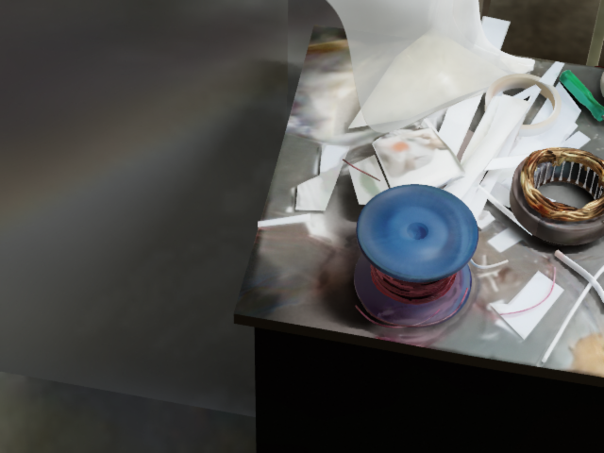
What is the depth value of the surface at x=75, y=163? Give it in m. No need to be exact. about 2.9 m
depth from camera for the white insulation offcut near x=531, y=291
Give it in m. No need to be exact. about 2.3 m
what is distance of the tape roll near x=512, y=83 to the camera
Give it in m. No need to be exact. about 2.5 m
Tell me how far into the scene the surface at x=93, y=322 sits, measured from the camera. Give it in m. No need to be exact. about 3.2 m
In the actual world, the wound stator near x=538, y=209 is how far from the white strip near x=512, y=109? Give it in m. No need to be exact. about 0.2 m
